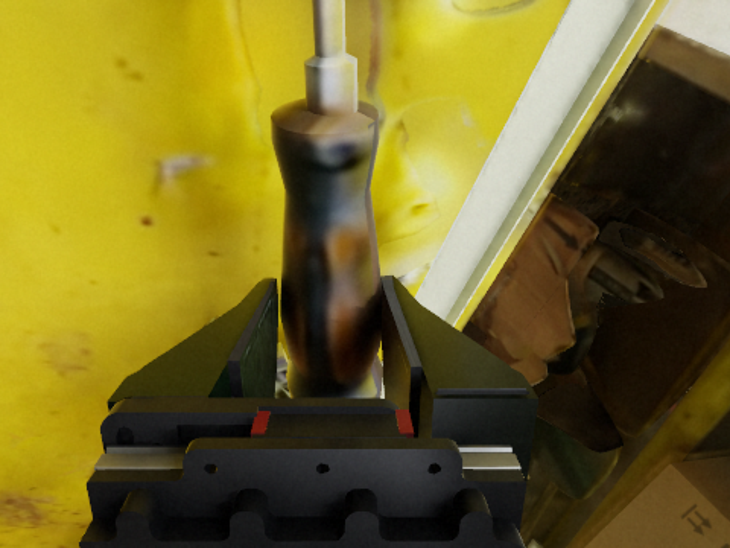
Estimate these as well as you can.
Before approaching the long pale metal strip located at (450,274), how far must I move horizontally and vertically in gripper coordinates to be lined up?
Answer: right: 6.6 cm and down: 2.2 cm
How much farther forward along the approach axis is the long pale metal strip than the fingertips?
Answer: 10.1 cm
